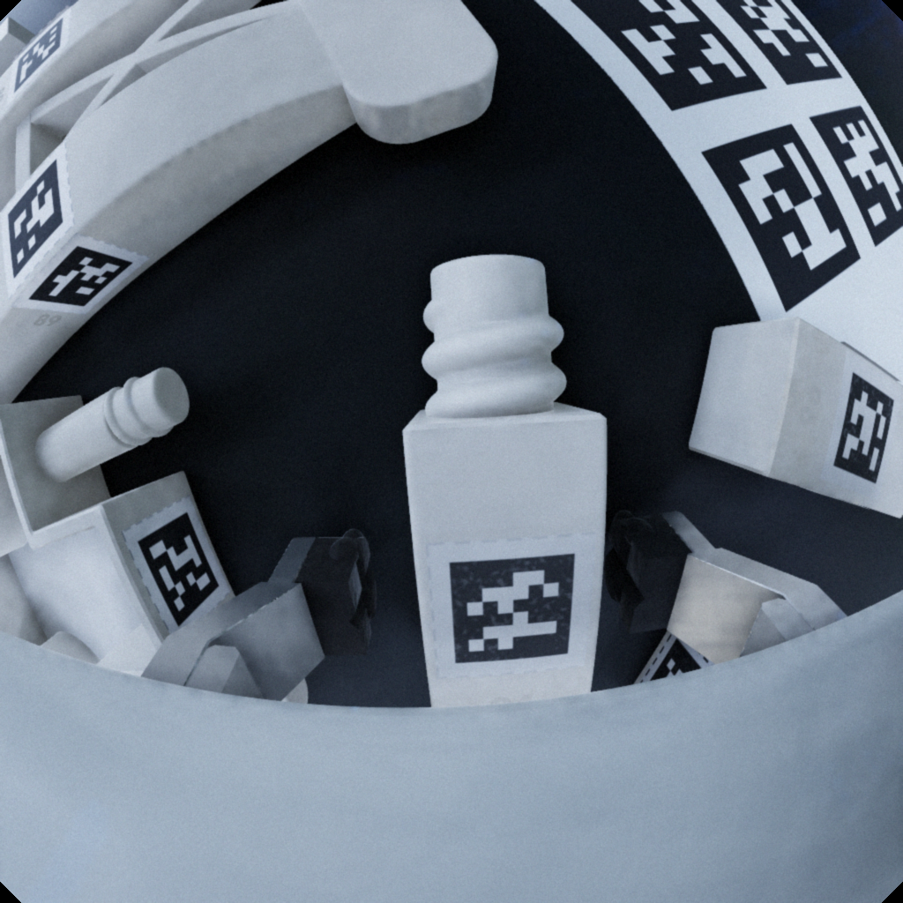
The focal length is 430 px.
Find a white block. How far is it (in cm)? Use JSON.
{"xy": [488, 499], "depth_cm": 6.2}
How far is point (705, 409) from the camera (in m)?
0.085
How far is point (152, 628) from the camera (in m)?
0.065
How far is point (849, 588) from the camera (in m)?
0.101
